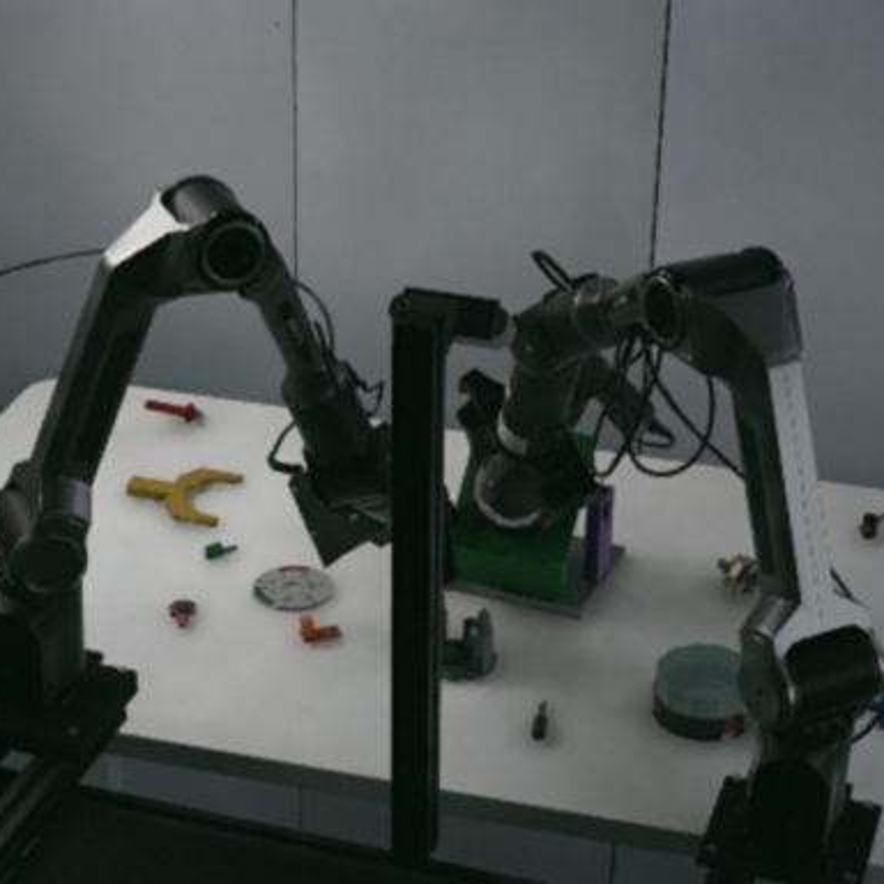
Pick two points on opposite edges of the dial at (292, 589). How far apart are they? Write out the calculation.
True span ≈ 7.4 cm
Edges: (253, 589), (333, 589)
Span in the image = 333 − 253 = 80 px
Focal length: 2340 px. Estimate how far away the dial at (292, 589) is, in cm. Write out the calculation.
Depth = focal length × true span / span in the image = 2340 × 7.4 / 80 = 216.4 cm
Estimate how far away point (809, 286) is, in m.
2.399
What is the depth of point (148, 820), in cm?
184.9
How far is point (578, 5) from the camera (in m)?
2.331
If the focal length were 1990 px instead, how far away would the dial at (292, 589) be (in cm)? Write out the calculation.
Depth = focal length × true span / span in the image = 1990 × 7.4 / 80 = 184.1 cm
